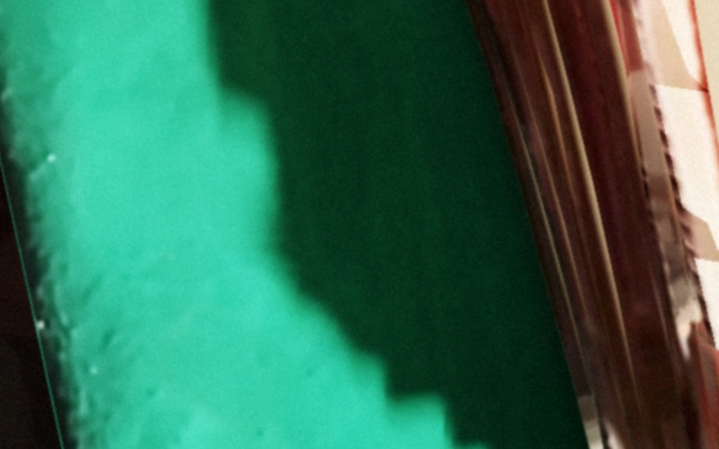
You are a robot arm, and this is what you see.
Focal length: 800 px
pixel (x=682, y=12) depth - 5 inches
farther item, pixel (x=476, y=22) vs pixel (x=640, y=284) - pixel (x=476, y=22)
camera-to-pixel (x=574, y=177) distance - 7 inches
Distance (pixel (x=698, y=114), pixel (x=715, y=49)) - 1 inch
